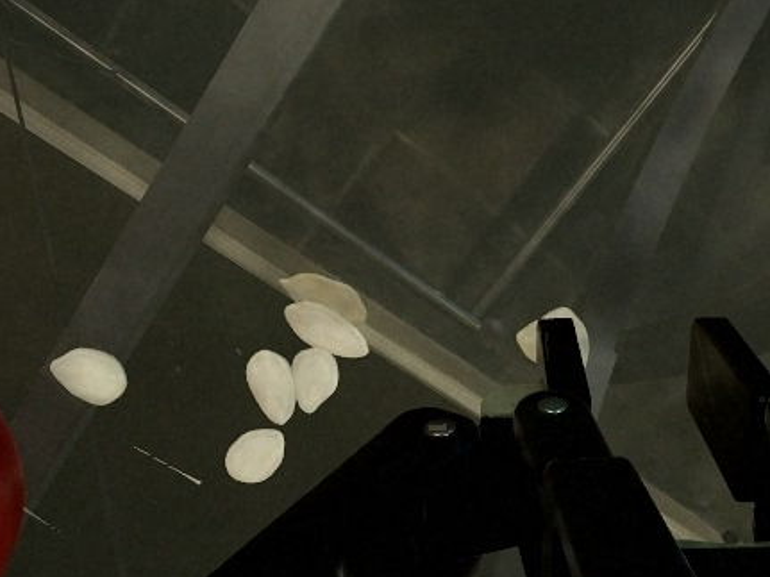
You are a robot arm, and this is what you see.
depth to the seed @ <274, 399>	19 cm.
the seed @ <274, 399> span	2 cm.
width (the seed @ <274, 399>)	1 cm.
